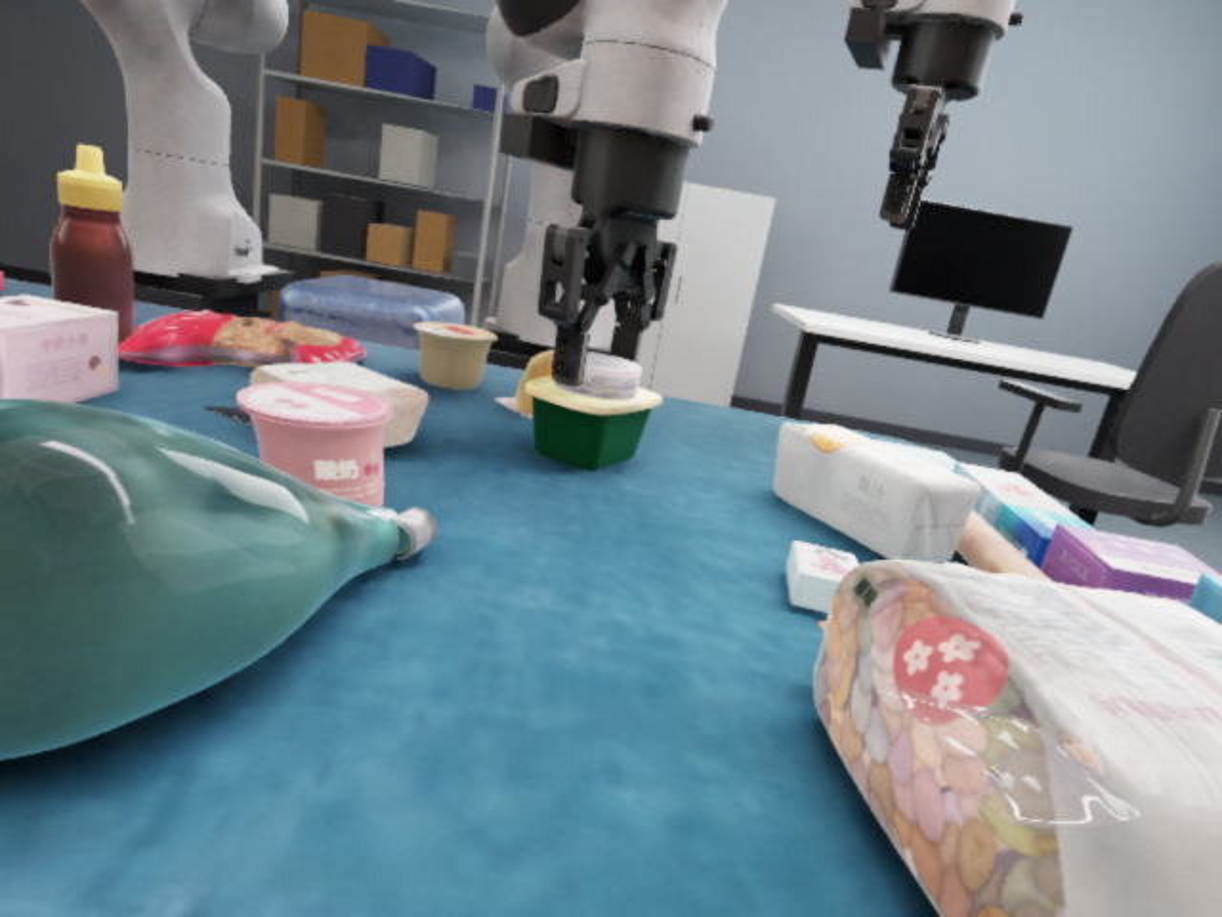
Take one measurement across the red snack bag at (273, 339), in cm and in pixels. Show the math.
Physical size ≈ 19.3 cm
Edge pixels: (130, 336), (356, 342)
Size in pixels = √((356 − 130)² + (342 − 336)²) = 226 px
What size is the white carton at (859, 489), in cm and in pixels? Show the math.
Physical size ≈ 13.2 cm
Edge pixels: (777, 456), (962, 532)
Size in pixels = √((962 − 777)² + (532 − 456)²) = 200 px
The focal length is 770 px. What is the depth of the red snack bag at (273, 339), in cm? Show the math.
Distance from the camera = focal length × physical size ÷ size in pixels = 770 × 19.3 ÷ 226 = 65.8 cm
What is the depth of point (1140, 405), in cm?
194.2
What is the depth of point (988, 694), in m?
0.212
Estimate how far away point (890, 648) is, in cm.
24.7
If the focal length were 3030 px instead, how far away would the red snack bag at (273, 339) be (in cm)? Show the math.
Distance from the camera = focal length × physical size ÷ size in pixels = 3030 × 19.3 ÷ 226 = 258.8 cm
